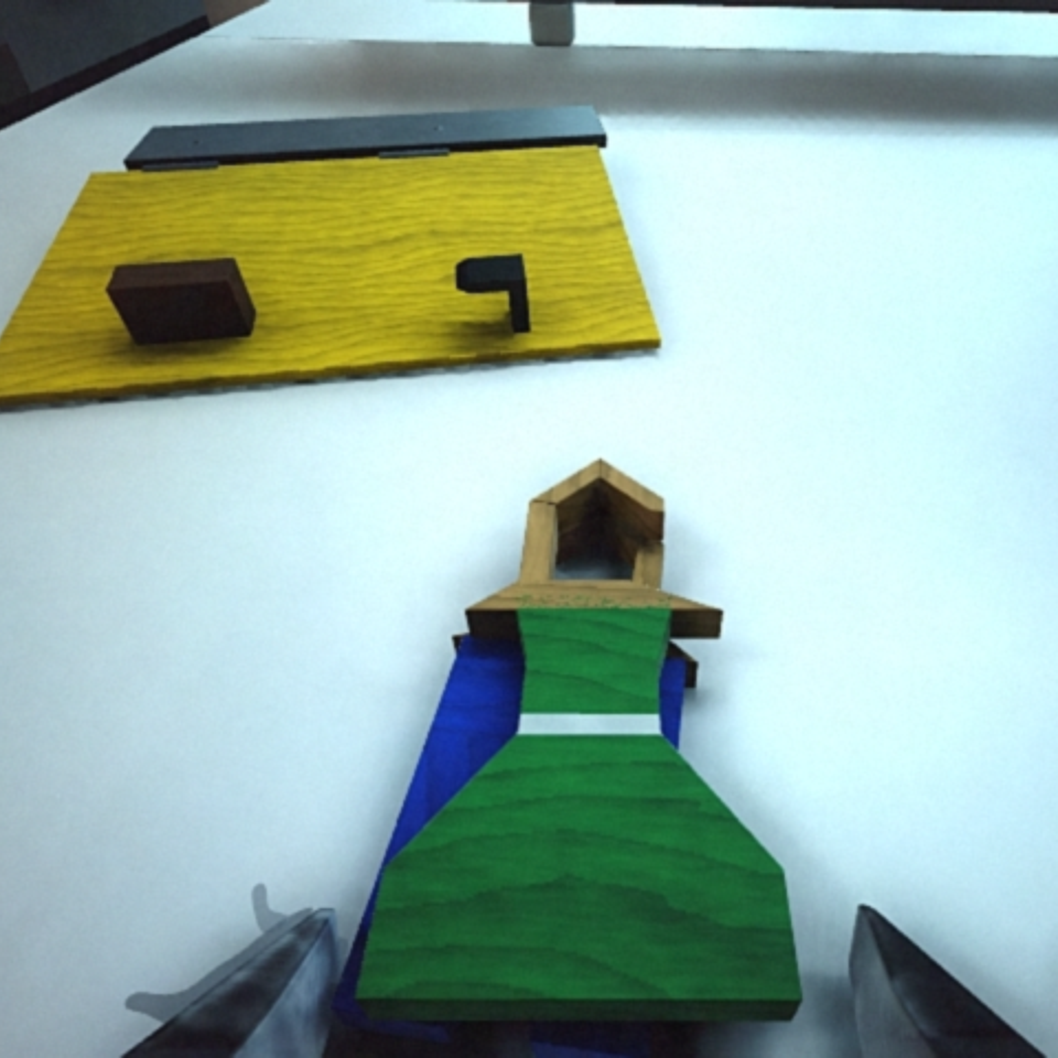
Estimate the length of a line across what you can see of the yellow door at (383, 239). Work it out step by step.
Actual span ~ 15.5 cm
Edge pixels: (37, 270), (621, 218)
Span in the image = sqrt((621 - 37)**2 + (270 - 218)**2) = 586 px
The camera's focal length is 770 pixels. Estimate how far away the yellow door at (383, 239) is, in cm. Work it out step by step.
Depth = focal length * actual span / span in the image = 770 * 15.5 / 586 = 20.4 cm
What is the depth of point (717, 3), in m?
0.387
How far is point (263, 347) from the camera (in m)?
0.182
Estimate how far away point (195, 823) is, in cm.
10.4
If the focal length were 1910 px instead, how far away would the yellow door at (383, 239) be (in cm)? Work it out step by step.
Depth = focal length * actual span / span in the image = 1910 * 15.5 / 586 = 50.5 cm
